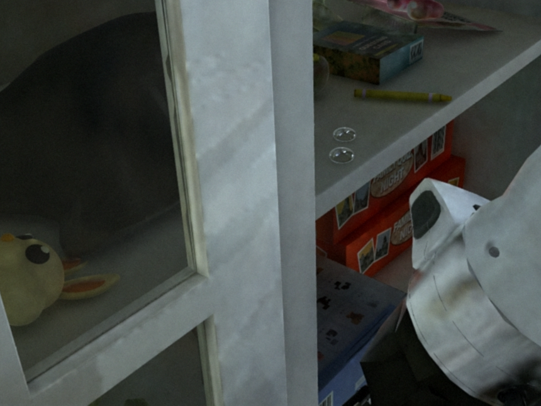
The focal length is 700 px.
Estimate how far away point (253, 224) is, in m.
0.40
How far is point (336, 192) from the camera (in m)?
0.53
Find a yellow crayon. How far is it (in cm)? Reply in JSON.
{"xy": [393, 95], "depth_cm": 64.9}
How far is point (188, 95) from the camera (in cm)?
32.8
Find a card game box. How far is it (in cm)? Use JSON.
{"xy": [350, 53], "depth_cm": 68.8}
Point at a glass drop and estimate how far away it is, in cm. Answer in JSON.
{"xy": [343, 152], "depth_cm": 55.0}
